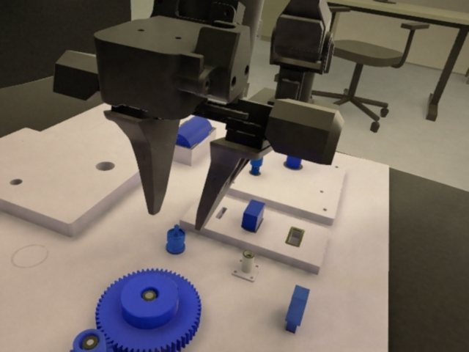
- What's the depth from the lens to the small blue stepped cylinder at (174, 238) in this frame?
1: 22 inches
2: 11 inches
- 2
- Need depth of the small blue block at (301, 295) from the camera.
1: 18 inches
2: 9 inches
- 2
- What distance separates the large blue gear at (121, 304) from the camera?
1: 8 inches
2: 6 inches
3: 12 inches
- 1
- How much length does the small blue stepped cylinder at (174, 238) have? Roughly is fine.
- 1 inch
